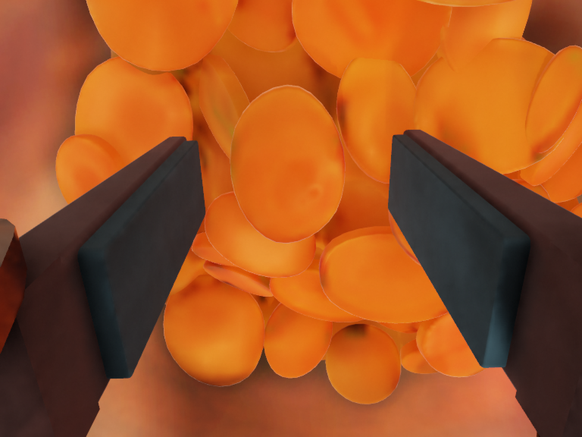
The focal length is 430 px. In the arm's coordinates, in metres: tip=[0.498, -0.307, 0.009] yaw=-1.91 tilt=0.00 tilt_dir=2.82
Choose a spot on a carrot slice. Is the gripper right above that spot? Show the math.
Carrot slice: pixel (283, 208)
Going straight down, the gripper lands at: (295, 161)
Gap right in the picture ≈ -0.004 m
Gap up in the picture ≈ -0.014 m
Picture right, in the arm's axes = (cos(yaw), sin(yaw)) = (cos(-1.91), sin(-1.91)) = (-0.333, -0.943)
Picture up, in the arm's axes = (-sin(yaw), cos(yaw)) = (0.943, -0.333)
Move = gap right × picture right + gap up × picture up = -0.004 × (-0.333, -0.943) + (-0.014) × (0.943, -0.333) = (-0.012, 0.008) m
Goal = tip + move = (0.498, -0.307) + (-0.012, 0.008) = (0.486, -0.299) m
Distance to move = √((-0.012)² + 0.008²) = 0.014 m
Lined up (within 0.02 m)? 0.014 < 0.02, so yes
